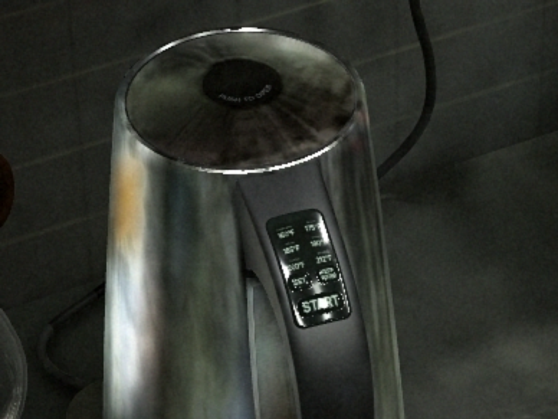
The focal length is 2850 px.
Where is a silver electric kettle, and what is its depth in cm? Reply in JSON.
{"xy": [227, 200], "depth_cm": 129.0}
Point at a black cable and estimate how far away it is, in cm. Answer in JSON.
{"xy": [426, 39], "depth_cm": 150.0}
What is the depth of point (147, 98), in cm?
132.3
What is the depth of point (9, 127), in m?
1.504
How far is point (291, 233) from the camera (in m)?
1.271
